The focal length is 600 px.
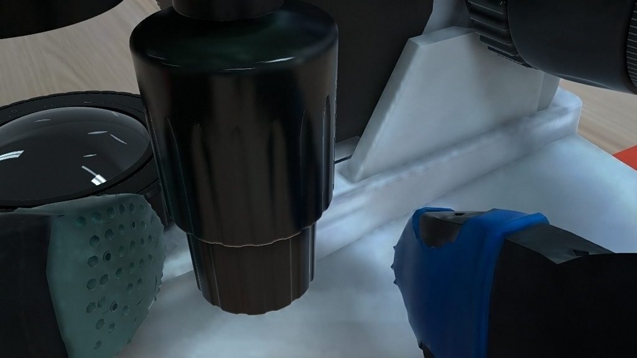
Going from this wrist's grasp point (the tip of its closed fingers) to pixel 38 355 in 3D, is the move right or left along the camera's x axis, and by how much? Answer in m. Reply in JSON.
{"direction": "left", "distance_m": 0.031}

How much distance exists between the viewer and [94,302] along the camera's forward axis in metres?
0.089

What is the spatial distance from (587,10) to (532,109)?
0.239ft

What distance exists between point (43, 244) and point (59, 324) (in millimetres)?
13

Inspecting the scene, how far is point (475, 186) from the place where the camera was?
0.178m

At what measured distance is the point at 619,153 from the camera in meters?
0.305

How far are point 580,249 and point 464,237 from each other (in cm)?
1.5

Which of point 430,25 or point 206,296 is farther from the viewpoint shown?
point 430,25

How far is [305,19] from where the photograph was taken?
8.0 cm

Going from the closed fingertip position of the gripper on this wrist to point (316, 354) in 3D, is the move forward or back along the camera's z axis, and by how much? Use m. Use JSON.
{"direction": "forward", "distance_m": 0.037}

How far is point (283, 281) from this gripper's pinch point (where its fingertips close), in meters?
0.019

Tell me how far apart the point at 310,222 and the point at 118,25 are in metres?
0.420

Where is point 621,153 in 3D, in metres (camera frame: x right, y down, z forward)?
(0.156, -0.013, 0.306)

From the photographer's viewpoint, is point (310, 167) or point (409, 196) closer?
point (310, 167)

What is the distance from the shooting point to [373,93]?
0.523ft

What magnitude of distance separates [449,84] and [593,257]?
10.6 cm

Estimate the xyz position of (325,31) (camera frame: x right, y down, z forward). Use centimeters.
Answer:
(0.1, -1.9, 7.7)

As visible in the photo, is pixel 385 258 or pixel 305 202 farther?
pixel 385 258

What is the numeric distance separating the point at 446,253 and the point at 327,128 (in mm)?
24

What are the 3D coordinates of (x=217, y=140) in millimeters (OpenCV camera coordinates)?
(-13, -5, 74)

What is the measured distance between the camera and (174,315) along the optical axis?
13.7cm

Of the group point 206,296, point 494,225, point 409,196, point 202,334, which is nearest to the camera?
point 494,225

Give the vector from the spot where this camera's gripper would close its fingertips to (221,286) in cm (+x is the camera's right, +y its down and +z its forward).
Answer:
(-0.7, 0.7, -1.9)

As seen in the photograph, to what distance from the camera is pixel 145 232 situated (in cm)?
10.1

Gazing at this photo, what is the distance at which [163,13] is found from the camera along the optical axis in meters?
0.083

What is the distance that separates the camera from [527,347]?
7.2 centimetres

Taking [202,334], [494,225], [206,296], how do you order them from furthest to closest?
[202,334], [206,296], [494,225]
